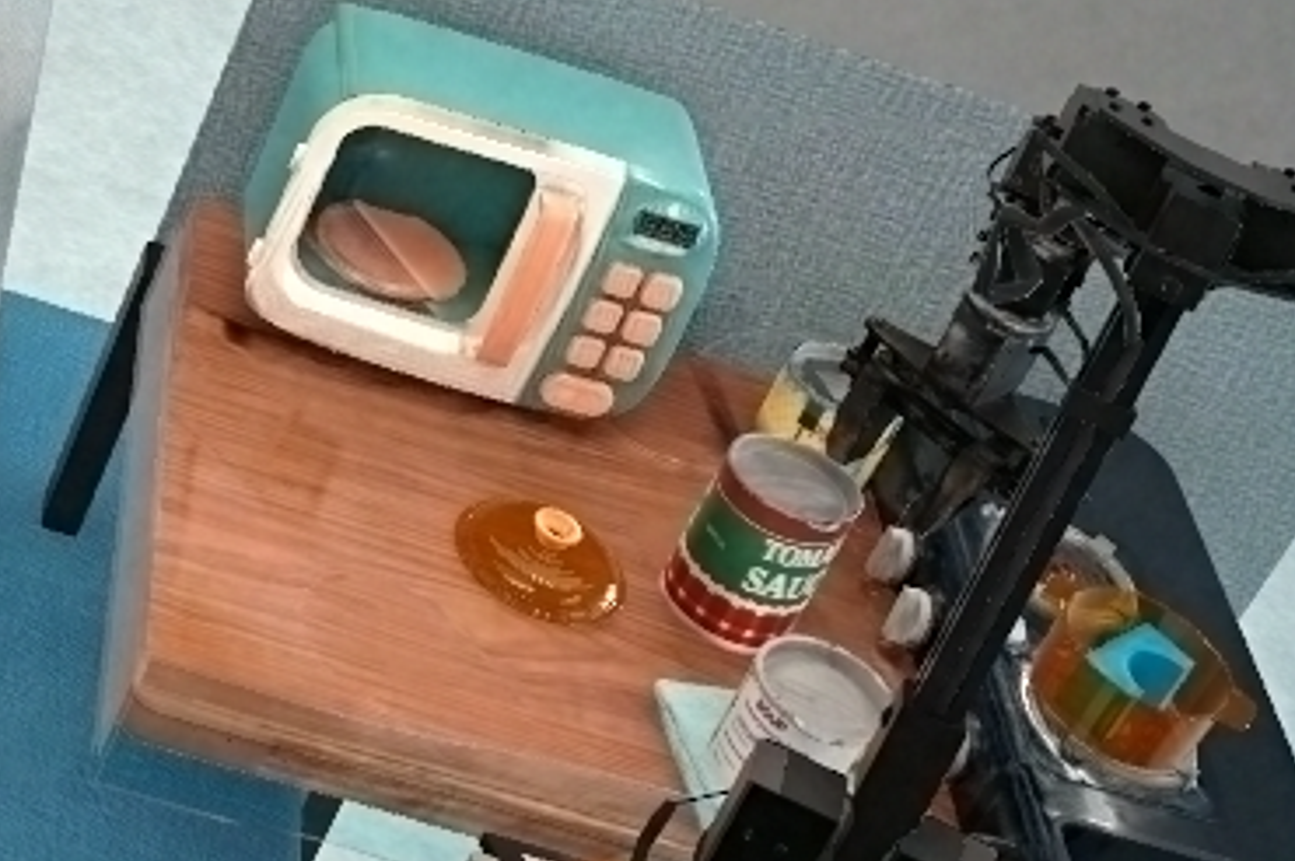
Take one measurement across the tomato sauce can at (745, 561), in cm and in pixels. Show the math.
True size ≈ 6.7 cm
Edges: (686, 529), (811, 597)
Size in the image = √((811 - 686)² + (597 - 529)²) = 142 px
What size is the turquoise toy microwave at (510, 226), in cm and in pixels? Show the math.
True size ≈ 23.1 cm
Edges: (262, 150), (706, 286)
Size in the image = √((706 - 262)² + (286 - 150)²) = 464 px
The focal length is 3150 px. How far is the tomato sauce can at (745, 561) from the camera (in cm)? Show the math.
Depth = focal length · true size / size in the image = 3150 · 6.7 / 142 = 148.6 cm
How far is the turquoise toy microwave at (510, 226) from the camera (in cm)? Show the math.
Depth = focal length · true size / size in the image = 3150 · 23.1 / 464 = 156.8 cm
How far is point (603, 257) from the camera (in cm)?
154.8
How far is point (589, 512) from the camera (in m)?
1.56
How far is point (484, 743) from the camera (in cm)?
137.9
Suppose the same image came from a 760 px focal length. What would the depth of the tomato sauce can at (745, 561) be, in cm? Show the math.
Depth = focal length · true size / size in the image = 760 · 6.7 / 142 = 35.9 cm
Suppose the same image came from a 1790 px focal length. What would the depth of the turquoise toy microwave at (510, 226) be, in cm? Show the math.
Depth = focal length · true size / size in the image = 1790 · 23.1 / 464 = 89.1 cm
